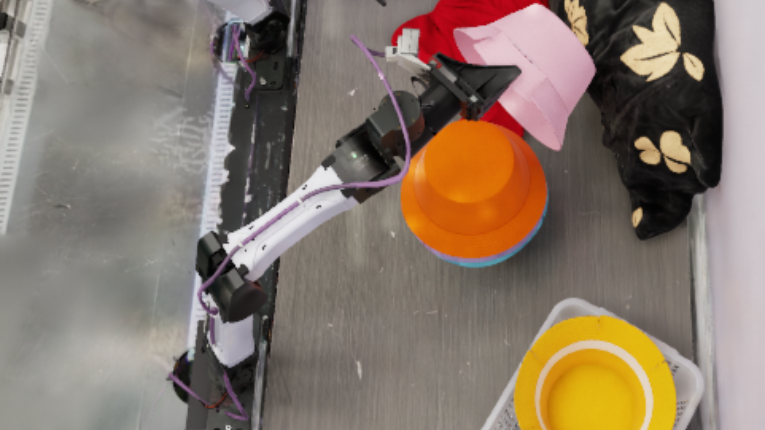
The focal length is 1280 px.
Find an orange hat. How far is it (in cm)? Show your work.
Location: (460, 209)
Edge pixels: (424, 242), (524, 141)
Size in the image = √((524 − 424)² + (242 − 141)²) = 142 px
Real size ≈ 23.1 cm
Distance = focal length × real size / size in the image = 1280 × 23.1 / 142 = 208.2 cm
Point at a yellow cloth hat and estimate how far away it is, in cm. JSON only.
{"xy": [587, 410], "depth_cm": 204.3}
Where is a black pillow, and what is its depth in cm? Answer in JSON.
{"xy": [633, 7], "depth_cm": 208.6}
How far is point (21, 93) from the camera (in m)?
2.348
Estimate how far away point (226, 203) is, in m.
2.238
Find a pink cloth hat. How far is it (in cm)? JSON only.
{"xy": [557, 51], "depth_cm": 185.3}
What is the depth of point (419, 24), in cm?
235.7
